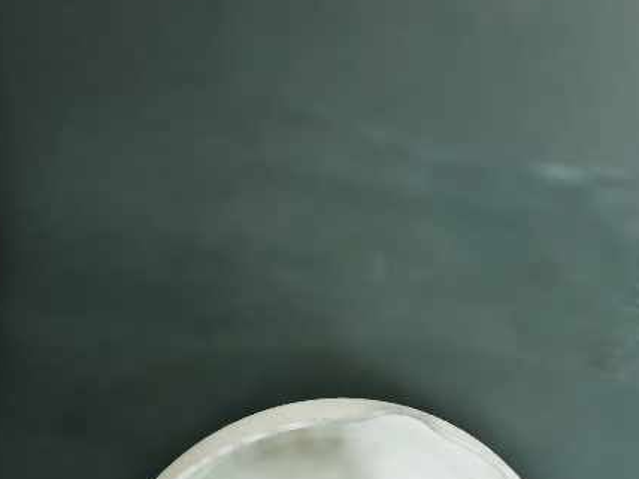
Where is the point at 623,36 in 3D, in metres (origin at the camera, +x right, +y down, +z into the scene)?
(0.077, -0.052, 0.233)

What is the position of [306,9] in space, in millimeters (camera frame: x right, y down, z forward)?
(-3, -58, 239)

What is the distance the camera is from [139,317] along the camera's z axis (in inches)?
9.93

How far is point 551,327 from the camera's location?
0.242 m

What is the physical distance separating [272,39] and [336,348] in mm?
82

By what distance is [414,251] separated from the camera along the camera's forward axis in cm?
24.4

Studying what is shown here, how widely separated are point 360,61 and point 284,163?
33 millimetres

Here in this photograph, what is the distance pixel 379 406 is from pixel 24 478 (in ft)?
0.354

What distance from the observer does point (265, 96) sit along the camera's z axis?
243mm

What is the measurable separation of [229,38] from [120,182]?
4.7cm

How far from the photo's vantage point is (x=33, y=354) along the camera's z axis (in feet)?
0.840

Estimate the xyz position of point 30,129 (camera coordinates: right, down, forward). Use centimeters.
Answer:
(-7.4, -2.8, 24.9)

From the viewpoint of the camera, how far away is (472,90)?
238 mm

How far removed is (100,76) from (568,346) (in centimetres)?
14.0

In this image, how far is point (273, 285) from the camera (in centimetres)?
24.8

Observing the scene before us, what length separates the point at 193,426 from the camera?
0.834ft

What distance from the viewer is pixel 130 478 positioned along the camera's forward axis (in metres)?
0.258
